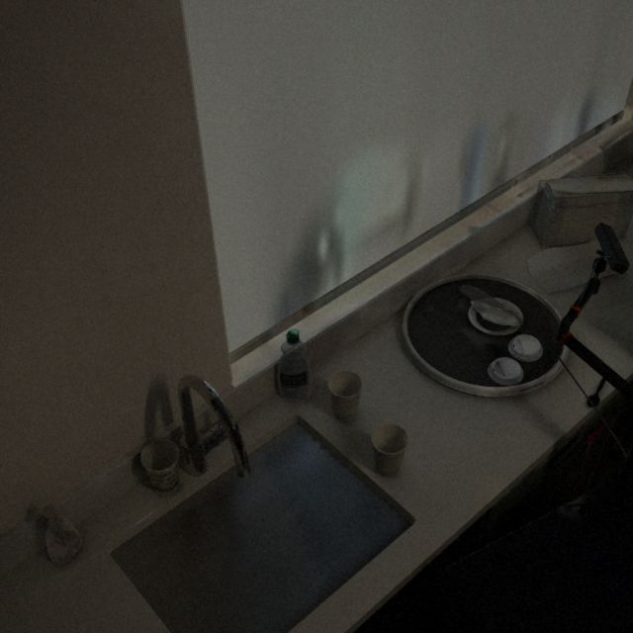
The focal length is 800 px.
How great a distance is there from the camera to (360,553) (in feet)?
5.897

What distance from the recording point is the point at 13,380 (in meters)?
1.489

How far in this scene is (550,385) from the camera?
209.5 cm

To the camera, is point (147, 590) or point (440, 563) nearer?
point (147, 590)

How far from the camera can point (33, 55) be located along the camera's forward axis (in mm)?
1187

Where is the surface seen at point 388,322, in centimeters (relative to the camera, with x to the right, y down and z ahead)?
(20.4, 1.8, 227.0)

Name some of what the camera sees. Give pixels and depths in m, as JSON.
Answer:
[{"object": "tap spout", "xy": [242, 466], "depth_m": 1.628}, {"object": "white cup lid", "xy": [528, 346], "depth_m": 2.140}, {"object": "dish soap bottle", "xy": [291, 368], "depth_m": 1.978}, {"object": "paper towels", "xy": [608, 186], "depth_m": 2.417}, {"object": "round tray", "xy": [429, 323], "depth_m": 2.232}]

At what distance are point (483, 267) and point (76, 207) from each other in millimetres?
1401

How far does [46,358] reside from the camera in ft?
4.979

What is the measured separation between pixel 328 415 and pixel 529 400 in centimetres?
52.0

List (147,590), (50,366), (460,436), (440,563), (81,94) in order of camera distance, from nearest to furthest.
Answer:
(81,94) < (50,366) < (147,590) < (440,563) < (460,436)

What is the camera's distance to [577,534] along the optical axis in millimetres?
1746

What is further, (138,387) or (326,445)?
(326,445)

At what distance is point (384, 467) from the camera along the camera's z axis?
186.1cm

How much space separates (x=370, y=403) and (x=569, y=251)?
875mm

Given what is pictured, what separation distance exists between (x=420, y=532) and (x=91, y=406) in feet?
2.537

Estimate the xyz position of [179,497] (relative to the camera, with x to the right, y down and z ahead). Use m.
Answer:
(-0.323, 0.427, 1.882)

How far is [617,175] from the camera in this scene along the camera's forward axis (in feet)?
8.076
